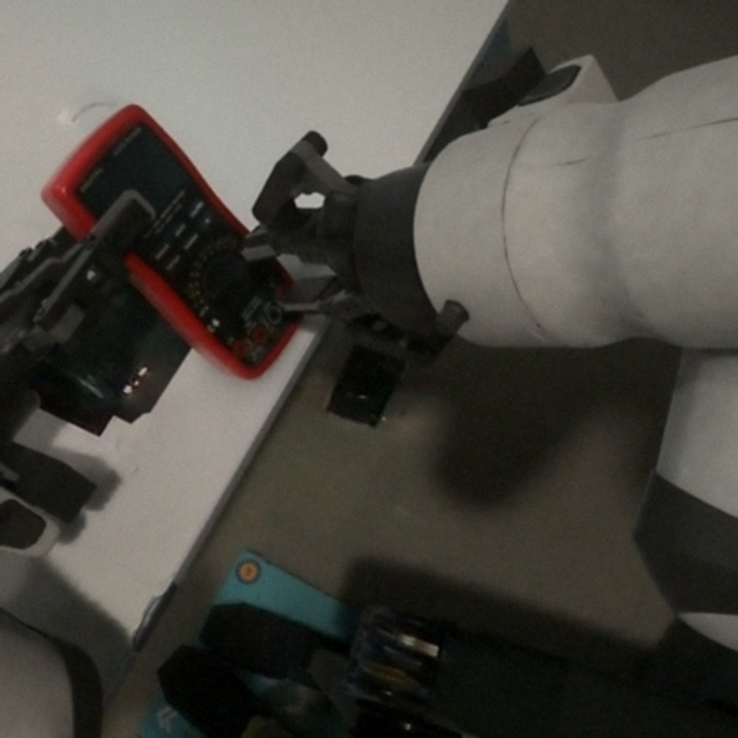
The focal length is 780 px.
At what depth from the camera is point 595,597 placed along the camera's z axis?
1174 mm

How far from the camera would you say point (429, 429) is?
1.26m

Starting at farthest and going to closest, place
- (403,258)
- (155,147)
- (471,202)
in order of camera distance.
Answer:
(155,147), (403,258), (471,202)

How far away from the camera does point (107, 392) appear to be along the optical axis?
1.772ft

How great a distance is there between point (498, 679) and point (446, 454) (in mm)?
632

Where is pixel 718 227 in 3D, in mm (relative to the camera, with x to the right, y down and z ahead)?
(92, -37, 204)

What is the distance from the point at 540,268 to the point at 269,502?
99.4cm

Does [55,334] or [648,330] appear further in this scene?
[55,334]

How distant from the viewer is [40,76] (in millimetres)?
646

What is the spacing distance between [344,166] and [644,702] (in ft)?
1.61

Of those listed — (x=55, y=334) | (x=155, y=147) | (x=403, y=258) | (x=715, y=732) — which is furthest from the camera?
(x=715, y=732)

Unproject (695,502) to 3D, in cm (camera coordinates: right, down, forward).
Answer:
(10.9, 4.5, 26.0)

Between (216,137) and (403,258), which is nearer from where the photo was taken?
(403,258)

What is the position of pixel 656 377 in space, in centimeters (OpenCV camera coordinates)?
(49.0, 1.5, 132.8)

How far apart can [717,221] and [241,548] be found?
1.05m

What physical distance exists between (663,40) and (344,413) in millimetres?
1080

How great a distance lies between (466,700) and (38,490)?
382 millimetres

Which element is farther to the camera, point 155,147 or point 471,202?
point 155,147

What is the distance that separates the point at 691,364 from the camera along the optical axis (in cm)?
29.0

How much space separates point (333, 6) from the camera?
0.70 metres

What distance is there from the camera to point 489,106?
1.122 feet

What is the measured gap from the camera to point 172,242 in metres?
0.48

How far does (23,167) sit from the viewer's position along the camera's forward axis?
609mm
